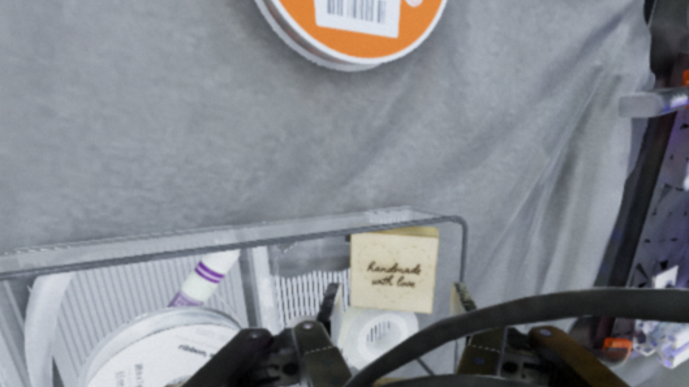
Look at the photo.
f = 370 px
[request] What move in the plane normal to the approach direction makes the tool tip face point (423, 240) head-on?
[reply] 1.6 cm to the right and 2.1 cm up
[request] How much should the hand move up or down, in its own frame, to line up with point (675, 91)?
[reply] 10.5 cm up
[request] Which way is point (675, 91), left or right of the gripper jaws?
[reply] Right
